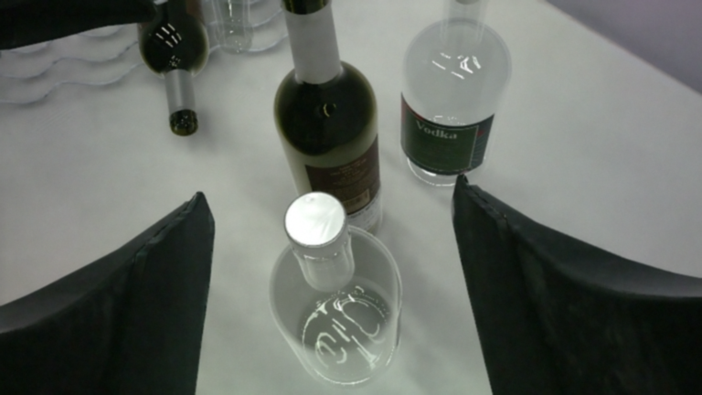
Is the clear flask bottle located at column 332, row 297 inside 10 cm of the manipulator's finger tips?
No
How far ahead of the fingertips, along the gripper's axis, is the clear bottle located at column 445, row 93 (centimetres)?
22.5 cm in the pointing direction.
Tell the distance of the fingers tips to point column 502, row 191. (Unit: centimetres)
That's about 44.3 cm.
How far ahead, along the approach direction, is point column 396, row 260 from the gripper fingers (centimetres)?
Approximately 16.2 cm.
Give the horizontal offset in the image from the fingertips to the clear bottle located at column 445, row 93. (Unit: centimetres)
From here, 9.1 cm to the right.
Robot, is point column 313, row 202 under 7 cm from your finger tips?
No
Say whether the arm needs to shift left or right to align with point column 396, row 260.
Right, as far as I can tell.
